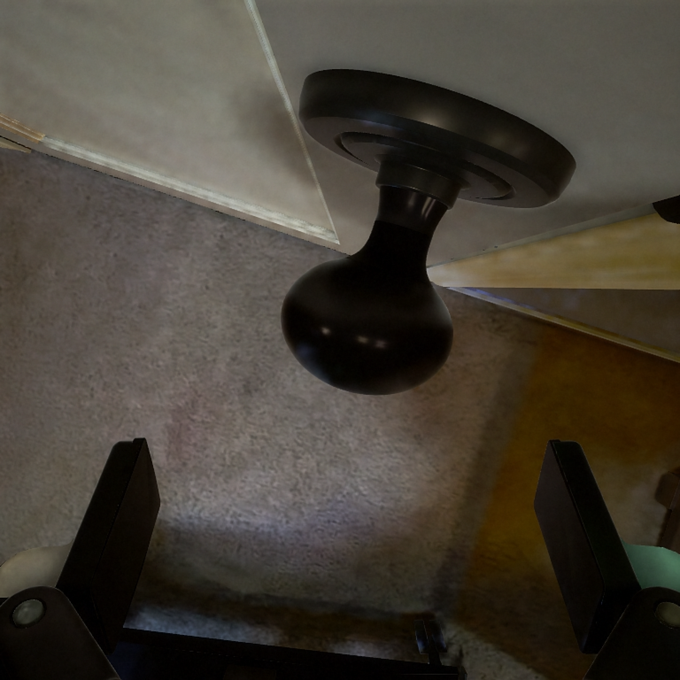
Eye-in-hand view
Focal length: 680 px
> What distance is the spot at (407,425) from the camera at?
108 centimetres.
> What distance is the spot at (403,352) from the camera at?
16 centimetres.
> What distance is the spot at (195,503) from the camera at?
110 centimetres.
> What distance is the spot at (138,372) from the camera at?
108 centimetres.
> What distance is the spot at (442,497) from the camera at?
109 centimetres.
